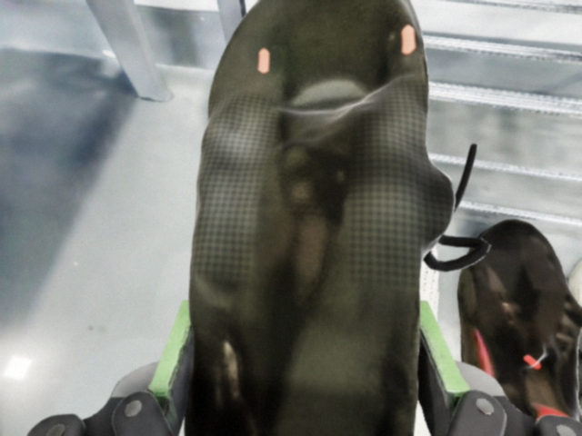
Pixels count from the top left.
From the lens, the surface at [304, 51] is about seventeen centimetres away.
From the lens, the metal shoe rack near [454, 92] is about twenty-seven centimetres away.
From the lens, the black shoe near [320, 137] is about fourteen centimetres away.
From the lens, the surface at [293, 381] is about ten centimetres away.
